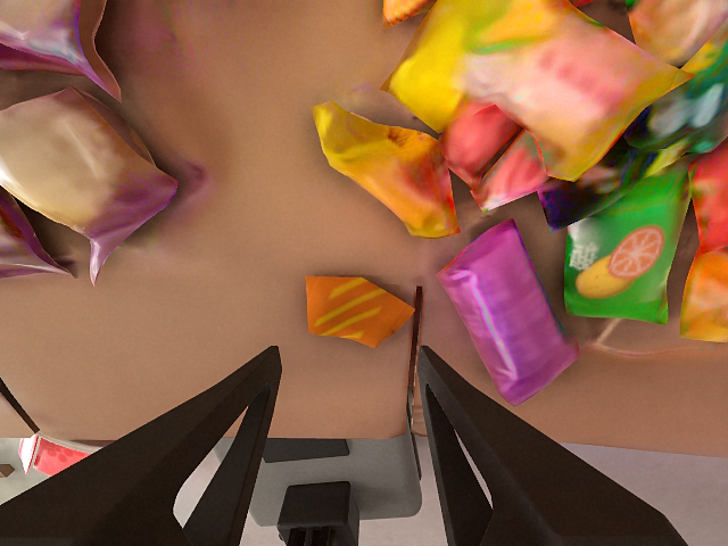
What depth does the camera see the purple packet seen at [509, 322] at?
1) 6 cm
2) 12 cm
2)
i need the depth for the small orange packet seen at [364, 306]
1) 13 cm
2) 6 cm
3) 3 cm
1)
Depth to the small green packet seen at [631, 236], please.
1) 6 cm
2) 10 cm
2)
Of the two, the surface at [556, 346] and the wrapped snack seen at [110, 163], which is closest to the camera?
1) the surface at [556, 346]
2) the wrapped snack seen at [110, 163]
2)
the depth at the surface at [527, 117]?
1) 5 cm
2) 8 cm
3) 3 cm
2)
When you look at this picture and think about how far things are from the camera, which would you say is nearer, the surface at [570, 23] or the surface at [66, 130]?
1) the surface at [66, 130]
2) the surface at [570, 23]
2)
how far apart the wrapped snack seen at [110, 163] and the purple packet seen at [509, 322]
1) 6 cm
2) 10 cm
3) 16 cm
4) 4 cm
3)
